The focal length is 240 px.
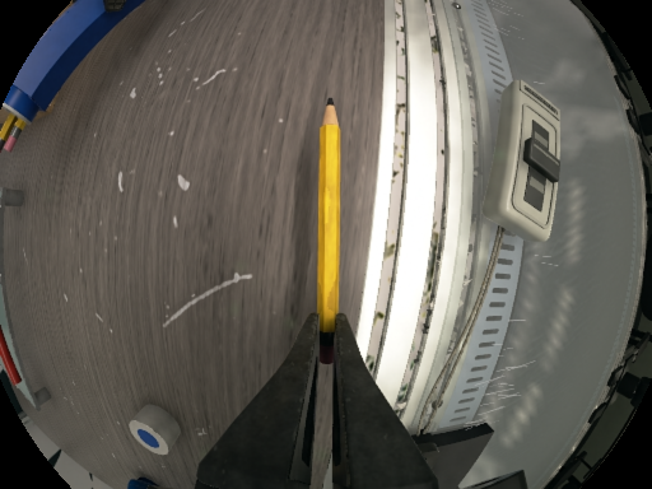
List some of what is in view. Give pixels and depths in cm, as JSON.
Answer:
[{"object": "switch box", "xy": [529, 141], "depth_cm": 10.3}, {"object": "pencil", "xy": [326, 176], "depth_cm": 9.5}, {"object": "blue white cylinder", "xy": [159, 439], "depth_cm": 11.3}]

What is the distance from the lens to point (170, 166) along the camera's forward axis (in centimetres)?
13.1

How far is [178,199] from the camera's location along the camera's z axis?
0.13 metres

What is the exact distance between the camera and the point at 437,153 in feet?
0.46

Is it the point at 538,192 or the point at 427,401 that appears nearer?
the point at 538,192

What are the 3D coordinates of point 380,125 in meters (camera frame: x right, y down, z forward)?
(0.033, -0.074, 0.135)

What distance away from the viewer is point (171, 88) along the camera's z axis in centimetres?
12.7

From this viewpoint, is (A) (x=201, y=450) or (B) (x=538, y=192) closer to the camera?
(B) (x=538, y=192)

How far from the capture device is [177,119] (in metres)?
0.13

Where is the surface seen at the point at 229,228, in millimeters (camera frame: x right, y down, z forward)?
(-56, -9, 135)

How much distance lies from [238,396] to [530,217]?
22.4 cm

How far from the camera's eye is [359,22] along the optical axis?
0.13 meters

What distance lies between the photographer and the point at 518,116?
10.9 centimetres

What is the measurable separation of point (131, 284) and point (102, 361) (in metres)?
0.10

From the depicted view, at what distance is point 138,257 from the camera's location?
0.13 metres

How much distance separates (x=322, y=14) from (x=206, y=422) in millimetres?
333

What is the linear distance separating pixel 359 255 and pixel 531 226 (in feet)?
0.36
